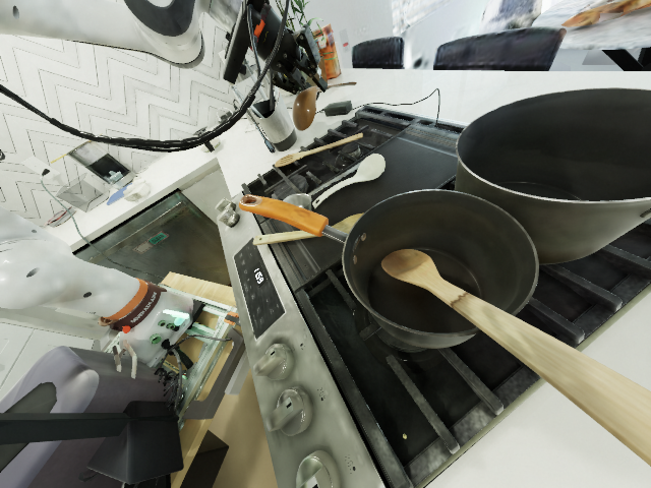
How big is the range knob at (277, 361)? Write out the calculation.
Actual span: about 5.4 cm
Edge pixels: (257, 361), (293, 361)
Span in the image = 293 - 257 = 36 px
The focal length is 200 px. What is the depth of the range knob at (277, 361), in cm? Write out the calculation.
Distance = focal length * actual span / span in the image = 200 * 5.4 / 36 = 30.0 cm
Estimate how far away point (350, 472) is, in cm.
22.0
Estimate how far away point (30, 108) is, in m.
0.27
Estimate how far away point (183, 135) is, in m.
1.41
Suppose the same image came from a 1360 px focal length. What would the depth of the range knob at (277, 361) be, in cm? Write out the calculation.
Distance = focal length * actual span / span in the image = 1360 * 5.4 / 36 = 204.0 cm
